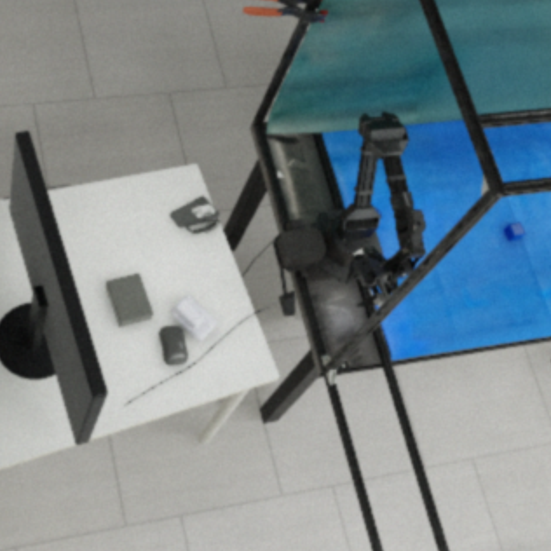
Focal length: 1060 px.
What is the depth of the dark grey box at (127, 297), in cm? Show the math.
Real span ≈ 12.4 cm
Edge pixels: (121, 277), (136, 322)
Span in the image = √((136 − 121)² + (322 − 277)²) = 47 px
Depth = focal length × real span ÷ span in the image = 1060 × 12.4 ÷ 47 = 279.7 cm
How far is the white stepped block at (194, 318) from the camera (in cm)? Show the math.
Real span ≈ 11.5 cm
Edge pixels: (178, 301), (208, 332)
Span in the image = √((208 − 178)² + (332 − 301)²) = 43 px
Depth = focal length × real span ÷ span in the image = 1060 × 11.5 ÷ 43 = 283.5 cm
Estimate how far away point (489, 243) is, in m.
3.017
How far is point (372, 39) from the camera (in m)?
2.725
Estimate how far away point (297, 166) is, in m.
3.003
